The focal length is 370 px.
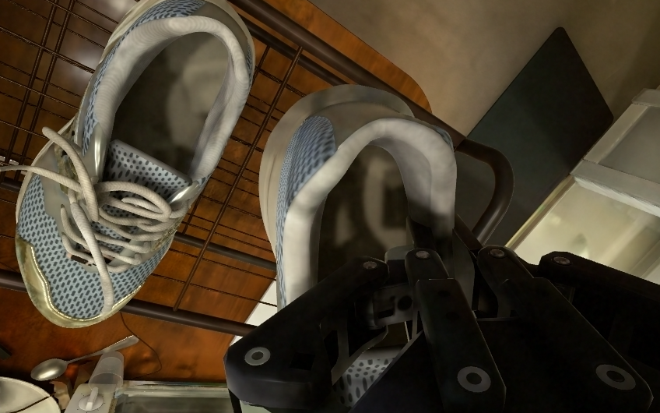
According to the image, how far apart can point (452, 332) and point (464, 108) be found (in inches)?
67.41

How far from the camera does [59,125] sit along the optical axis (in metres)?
0.556

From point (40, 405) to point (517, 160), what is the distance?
1.950 m

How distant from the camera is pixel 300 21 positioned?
591 millimetres

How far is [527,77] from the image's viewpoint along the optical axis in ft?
5.384

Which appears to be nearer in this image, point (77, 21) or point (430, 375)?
point (430, 375)

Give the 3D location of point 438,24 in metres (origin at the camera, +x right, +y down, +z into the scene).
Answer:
(0.429, -0.711, 1.450)

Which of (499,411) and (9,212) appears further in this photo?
(9,212)

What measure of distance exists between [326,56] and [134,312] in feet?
0.953

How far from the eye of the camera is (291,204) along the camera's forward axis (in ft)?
0.405

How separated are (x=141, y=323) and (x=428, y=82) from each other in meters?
1.346

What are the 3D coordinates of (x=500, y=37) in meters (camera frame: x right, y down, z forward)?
(0.721, -0.710, 1.543)

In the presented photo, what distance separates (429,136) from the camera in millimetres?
120

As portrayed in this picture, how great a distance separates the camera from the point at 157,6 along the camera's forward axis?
0.660 feet

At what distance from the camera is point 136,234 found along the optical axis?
23.4 cm

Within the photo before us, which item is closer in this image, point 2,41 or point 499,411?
point 499,411

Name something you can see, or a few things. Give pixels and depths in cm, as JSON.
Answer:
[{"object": "silver spoon", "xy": [45, 368], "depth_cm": 68.6}, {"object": "grey blue sneaker", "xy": [110, 178], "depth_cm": 21.3}, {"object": "wire shoe rack", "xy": [136, 307], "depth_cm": 34.9}, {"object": "small clear cup", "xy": [103, 382], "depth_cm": 68.9}]

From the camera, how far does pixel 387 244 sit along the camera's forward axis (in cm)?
20.0
